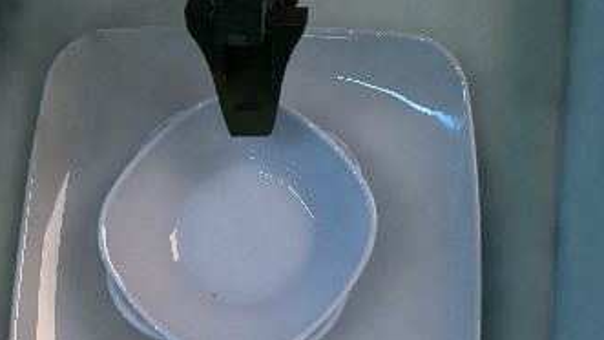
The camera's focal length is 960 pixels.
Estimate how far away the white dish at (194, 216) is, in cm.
47.3
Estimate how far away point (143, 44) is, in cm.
53.5
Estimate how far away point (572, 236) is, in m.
0.498
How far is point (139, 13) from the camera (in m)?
0.562
